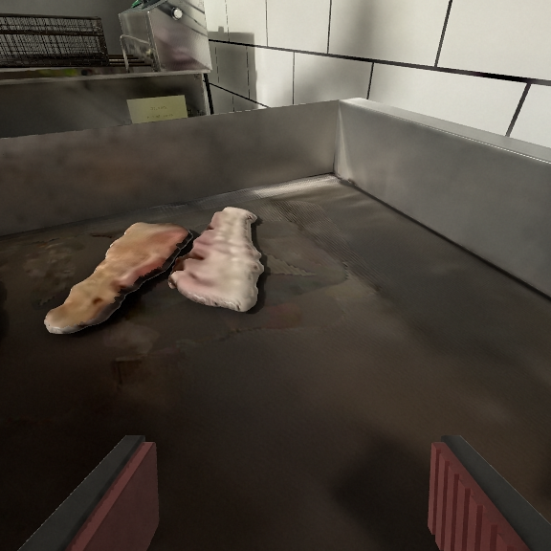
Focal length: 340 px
the bacon strip at column 219, row 277 depth along approach from the fingertips - 6 in
lateral correction for the bacon strip at column 219, row 277 - Left
Hand cam up/down from the tool axis for the metal griddle surround at column 478, row 199 - Up
fingertip-to-point at column 70, row 346 distance - 6 in
tool tip to the metal griddle surround at column 478, row 199 along axis - 7 in
